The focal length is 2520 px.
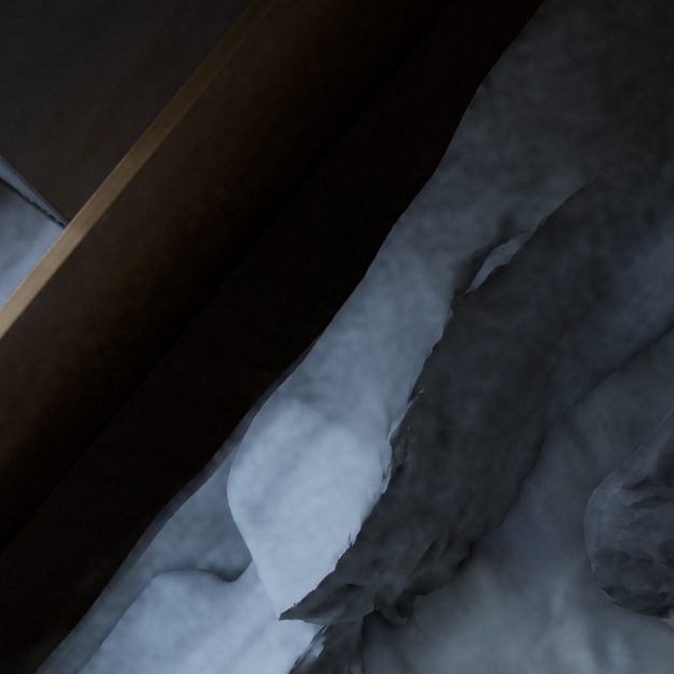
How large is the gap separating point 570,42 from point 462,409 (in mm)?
350

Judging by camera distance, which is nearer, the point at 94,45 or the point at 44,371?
the point at 94,45

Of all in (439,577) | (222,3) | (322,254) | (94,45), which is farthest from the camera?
(322,254)

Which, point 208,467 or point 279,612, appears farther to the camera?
point 208,467

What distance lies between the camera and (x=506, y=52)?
234.4 cm

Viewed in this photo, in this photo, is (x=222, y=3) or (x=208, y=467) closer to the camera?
(x=222, y=3)

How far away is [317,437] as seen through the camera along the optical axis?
2266mm

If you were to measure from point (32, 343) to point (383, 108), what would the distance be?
597mm

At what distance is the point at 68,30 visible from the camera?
1880 mm

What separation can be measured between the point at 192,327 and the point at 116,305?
0.25 meters

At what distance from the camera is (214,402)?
8.622 feet

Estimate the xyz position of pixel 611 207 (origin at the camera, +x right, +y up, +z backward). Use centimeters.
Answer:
(25.0, 11.8, -229.9)

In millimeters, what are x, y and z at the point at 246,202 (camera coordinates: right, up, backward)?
(-93, 137, -2583)

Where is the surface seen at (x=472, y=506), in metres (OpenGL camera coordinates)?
(0.127, -0.159, -2.364)

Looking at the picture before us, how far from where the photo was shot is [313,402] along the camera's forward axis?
2.29 m

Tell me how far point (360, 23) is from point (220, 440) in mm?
467

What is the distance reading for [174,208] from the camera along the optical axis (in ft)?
7.62

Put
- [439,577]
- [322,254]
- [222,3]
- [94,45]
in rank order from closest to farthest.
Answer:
1. [94,45]
2. [222,3]
3. [439,577]
4. [322,254]

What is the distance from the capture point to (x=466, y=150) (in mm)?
2310

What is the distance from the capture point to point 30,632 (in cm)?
261.1

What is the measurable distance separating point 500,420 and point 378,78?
53.0cm

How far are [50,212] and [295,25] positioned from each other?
0.28 m

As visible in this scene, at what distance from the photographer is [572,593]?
93.86 inches
